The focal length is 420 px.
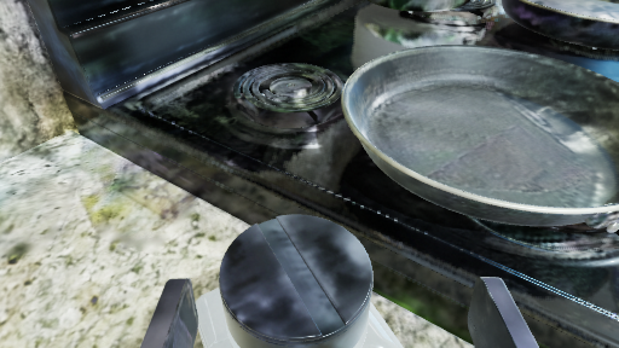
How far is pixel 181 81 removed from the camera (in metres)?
0.51

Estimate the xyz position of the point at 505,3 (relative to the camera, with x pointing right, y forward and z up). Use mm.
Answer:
(303, 648, 264)

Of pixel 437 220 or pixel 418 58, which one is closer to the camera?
pixel 437 220

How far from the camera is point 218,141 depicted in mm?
423

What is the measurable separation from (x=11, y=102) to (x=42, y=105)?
3.3 cm

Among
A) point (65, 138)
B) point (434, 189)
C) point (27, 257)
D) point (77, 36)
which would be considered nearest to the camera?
point (434, 189)

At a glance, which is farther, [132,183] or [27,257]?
[132,183]

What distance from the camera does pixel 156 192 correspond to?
0.44 metres

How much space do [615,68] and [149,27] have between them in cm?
60.6

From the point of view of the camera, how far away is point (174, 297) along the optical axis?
0.12m

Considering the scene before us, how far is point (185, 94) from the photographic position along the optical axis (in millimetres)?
502

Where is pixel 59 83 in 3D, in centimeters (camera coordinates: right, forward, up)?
(-29.6, 49.9, 10.7)

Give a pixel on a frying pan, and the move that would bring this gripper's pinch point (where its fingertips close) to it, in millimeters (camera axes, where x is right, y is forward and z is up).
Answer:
(522, 139), offset (192, 251, 65)

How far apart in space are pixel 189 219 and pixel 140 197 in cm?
6.5

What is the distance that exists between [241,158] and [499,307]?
0.983 ft

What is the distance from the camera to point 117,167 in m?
0.47

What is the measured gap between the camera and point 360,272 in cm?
14.7

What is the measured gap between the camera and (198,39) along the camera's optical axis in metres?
0.55
